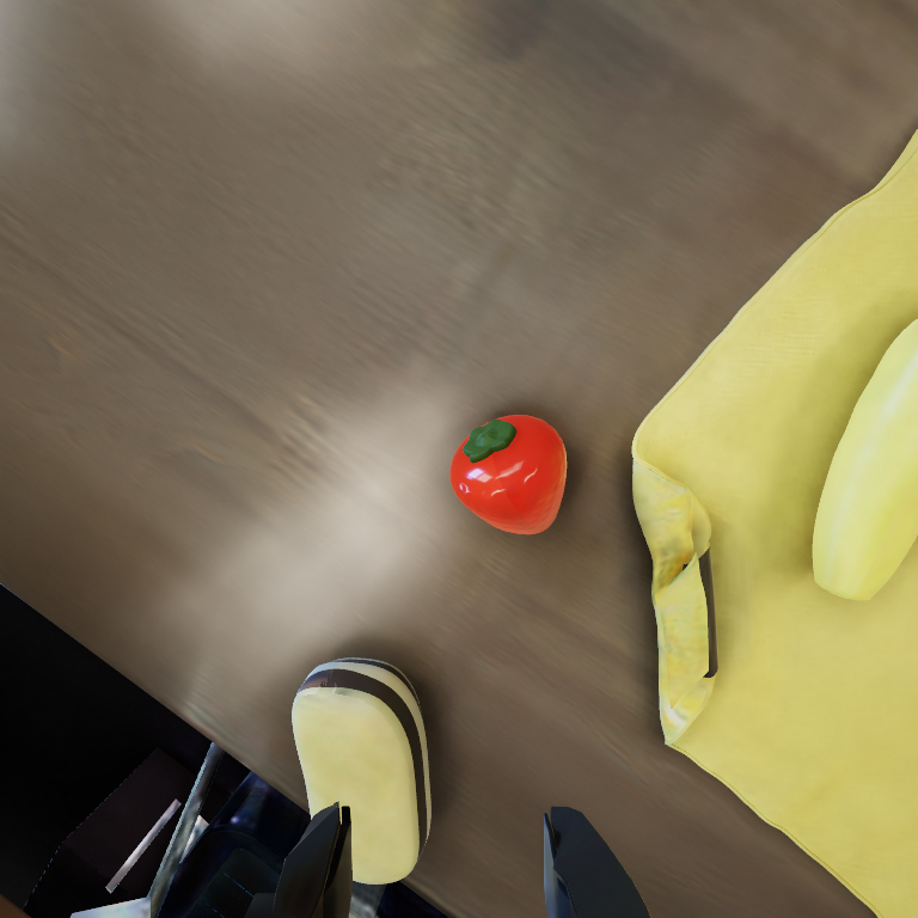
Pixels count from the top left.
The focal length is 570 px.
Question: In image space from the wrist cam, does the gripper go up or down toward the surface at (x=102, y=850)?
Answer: Down

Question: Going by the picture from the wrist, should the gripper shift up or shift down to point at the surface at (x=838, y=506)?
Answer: Up

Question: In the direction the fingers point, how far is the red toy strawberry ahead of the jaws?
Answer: 0.023 m

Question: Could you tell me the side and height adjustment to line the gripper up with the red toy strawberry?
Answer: Right by 0.016 m, up by 0.106 m

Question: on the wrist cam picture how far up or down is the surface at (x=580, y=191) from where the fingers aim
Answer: Up by 0.200 m

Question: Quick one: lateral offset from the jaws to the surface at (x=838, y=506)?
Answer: Right by 0.121 m

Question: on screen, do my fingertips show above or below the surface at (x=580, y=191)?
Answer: Below

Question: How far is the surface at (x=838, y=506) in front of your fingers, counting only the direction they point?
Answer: 0.019 m

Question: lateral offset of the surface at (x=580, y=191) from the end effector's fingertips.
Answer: Right by 0.044 m

